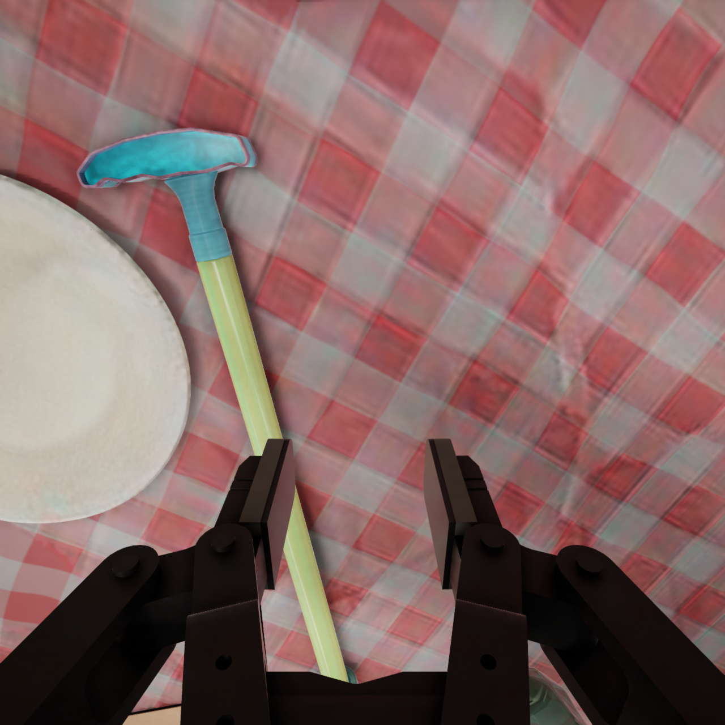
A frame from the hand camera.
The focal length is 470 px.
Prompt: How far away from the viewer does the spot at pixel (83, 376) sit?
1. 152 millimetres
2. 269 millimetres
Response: 2

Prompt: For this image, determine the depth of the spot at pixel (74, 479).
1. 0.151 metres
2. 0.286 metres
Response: 2

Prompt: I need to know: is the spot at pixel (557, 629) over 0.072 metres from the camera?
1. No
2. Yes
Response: 2

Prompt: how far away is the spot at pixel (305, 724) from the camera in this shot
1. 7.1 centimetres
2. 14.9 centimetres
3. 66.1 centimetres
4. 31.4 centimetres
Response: 1

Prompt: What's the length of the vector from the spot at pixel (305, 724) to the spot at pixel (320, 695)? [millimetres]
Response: 5 millimetres

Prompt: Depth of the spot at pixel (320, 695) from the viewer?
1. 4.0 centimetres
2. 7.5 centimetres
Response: 2

